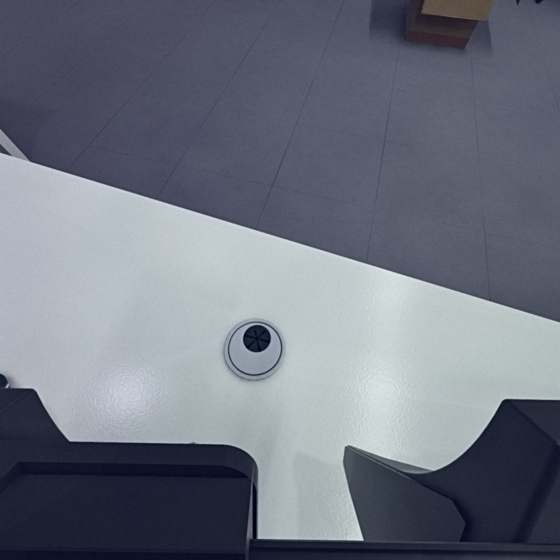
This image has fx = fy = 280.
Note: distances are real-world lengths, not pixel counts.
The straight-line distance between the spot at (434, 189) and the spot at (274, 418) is 1.49 meters.
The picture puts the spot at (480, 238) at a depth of 1.26 meters.
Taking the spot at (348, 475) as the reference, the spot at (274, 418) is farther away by 0.11 meters.
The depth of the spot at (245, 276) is 0.31 meters.
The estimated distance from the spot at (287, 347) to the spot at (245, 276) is 0.09 meters.
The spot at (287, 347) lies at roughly 0.28 meters from the camera.
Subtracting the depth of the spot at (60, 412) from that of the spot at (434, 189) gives 1.15 meters.
